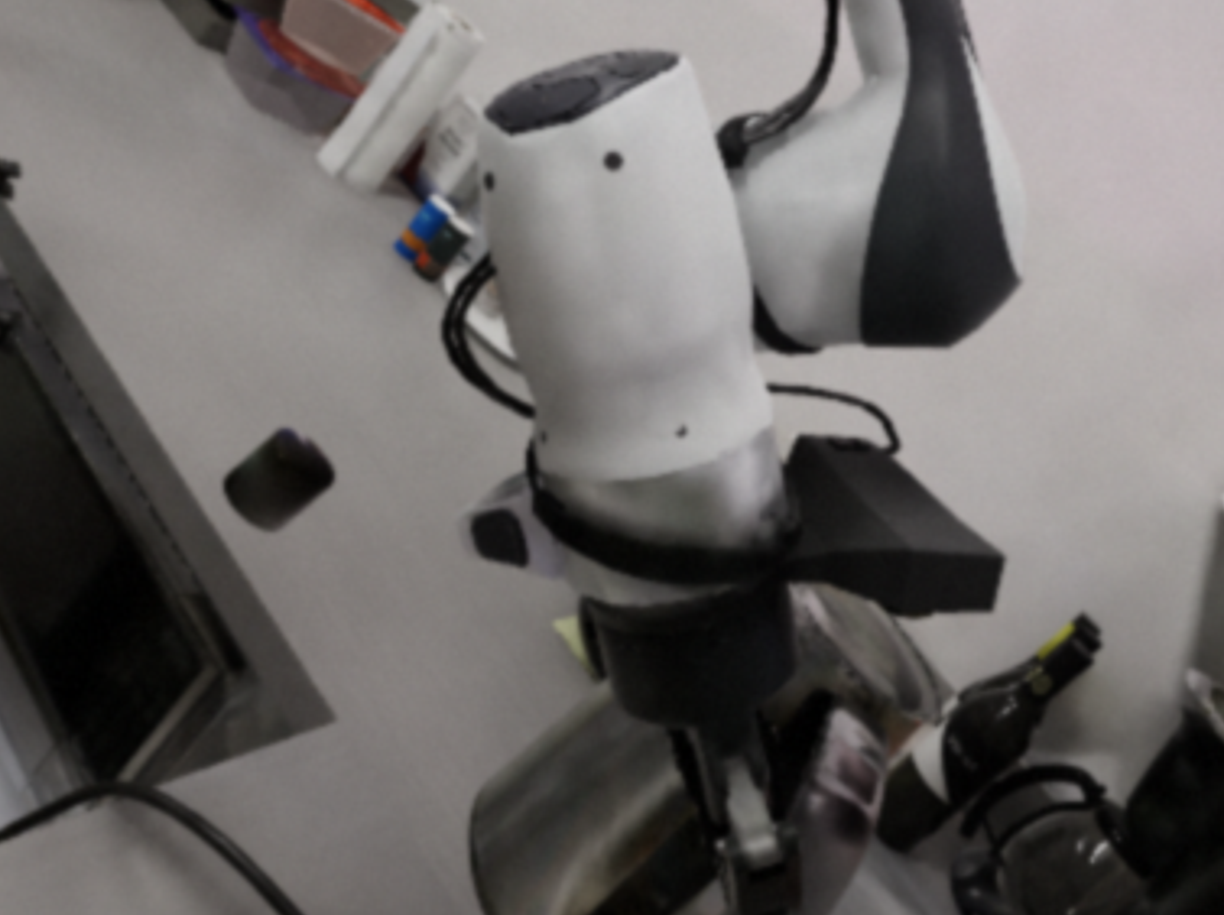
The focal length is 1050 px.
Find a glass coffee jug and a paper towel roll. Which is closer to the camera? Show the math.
Glass coffee jug: at (1063, 877), depth ≈ 106.9 cm
Paper towel roll: at (413, 66), depth ≈ 144.6 cm
Depths: 106.9 < 144.6
Closer: glass coffee jug
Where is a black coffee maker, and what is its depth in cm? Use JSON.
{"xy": [1193, 822], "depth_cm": 103.6}
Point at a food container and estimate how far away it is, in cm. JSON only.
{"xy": [316, 108], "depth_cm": 153.0}
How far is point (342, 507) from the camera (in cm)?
92.1
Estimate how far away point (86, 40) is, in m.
1.29
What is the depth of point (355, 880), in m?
0.65
